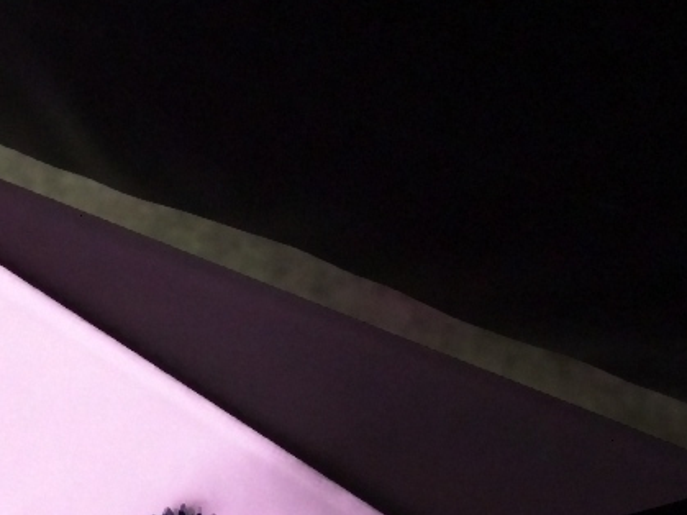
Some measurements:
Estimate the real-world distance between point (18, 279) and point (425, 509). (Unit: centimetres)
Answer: 14.8
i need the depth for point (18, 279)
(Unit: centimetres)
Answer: 18.1
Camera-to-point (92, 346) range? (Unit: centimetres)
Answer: 17.9
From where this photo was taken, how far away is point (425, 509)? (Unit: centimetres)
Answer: 19.1
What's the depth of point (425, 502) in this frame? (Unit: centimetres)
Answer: 19.2
